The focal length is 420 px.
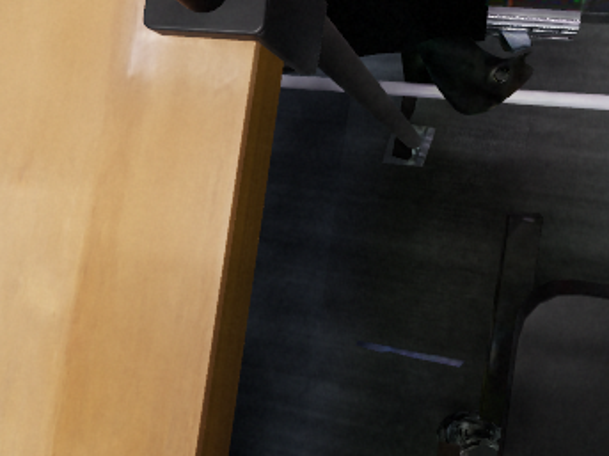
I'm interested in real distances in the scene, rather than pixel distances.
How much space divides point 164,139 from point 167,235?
0.134 feet

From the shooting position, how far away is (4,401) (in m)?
0.23

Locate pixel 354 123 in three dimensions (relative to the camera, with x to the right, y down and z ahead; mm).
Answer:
(141, -271, 1038)

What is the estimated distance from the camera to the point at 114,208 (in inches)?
8.21

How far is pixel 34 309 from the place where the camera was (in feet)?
0.74

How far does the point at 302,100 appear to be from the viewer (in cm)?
108.9

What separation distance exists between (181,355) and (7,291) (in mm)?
90

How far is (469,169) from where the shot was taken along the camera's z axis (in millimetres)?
931

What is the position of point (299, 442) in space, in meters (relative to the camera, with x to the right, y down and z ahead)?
(0.020, 0.504, 1.140)

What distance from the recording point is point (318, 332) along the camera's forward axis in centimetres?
110.5

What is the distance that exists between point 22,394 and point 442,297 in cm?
87.9

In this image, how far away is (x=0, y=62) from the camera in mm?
230

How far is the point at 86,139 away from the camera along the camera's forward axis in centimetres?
21.3

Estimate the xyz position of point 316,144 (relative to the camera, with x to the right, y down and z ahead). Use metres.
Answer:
(0.052, -0.222, 1.080)

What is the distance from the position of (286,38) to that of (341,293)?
0.93 m

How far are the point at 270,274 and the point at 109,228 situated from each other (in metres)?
0.94

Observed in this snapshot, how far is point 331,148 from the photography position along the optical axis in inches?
41.96

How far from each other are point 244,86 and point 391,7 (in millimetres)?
701
